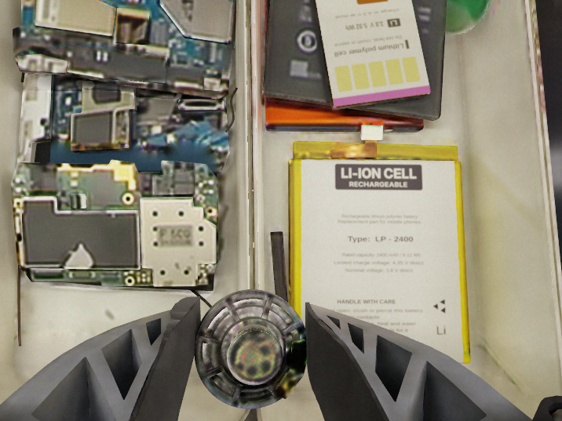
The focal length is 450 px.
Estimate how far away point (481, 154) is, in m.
0.167
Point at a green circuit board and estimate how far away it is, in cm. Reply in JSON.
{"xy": [95, 204], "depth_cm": 15.2}
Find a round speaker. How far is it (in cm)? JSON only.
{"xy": [260, 349], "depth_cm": 10.7}
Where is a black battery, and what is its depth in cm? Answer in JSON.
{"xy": [286, 25], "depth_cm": 16.7}
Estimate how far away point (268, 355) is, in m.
0.107
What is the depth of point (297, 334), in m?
0.116
